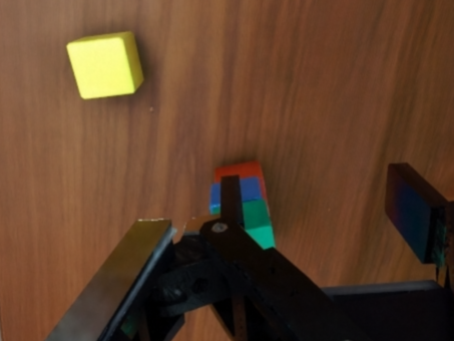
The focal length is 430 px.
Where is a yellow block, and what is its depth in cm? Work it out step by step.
Location: (91, 63)
Edges: (99, 35), (112, 96)
Size in pixels = √((112 - 99)² + (96 - 35)²) = 62 px
Real size ≈ 3.2 cm
Depth = focal length × real size / size in pixels = 430 × 3.2 / 62 = 22.2 cm
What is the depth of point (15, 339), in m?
0.330
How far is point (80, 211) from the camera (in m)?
0.288
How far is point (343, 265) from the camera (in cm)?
31.7
